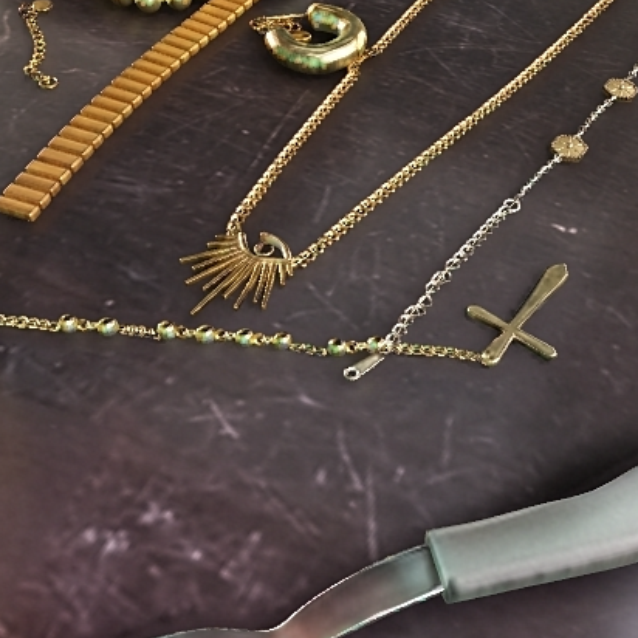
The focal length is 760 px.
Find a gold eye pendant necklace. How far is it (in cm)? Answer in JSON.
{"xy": [243, 262], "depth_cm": 15.1}
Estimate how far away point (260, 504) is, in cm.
12.4
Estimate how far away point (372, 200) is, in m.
0.17
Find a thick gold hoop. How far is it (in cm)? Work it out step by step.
Position in the image: (290, 41)
Opposite edges: (269, 51), (363, 27)
Span in pixels = sqrt((363 - 269)**2 + (51 - 27)**2) = 97 px
Real span ~ 2.4 cm
Depth = focal length * real span / span in pixels = 760 * 2.4 / 97 = 18.8 cm
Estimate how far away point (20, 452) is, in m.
0.13
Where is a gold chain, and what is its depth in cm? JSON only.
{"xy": [37, 6], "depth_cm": 20.0}
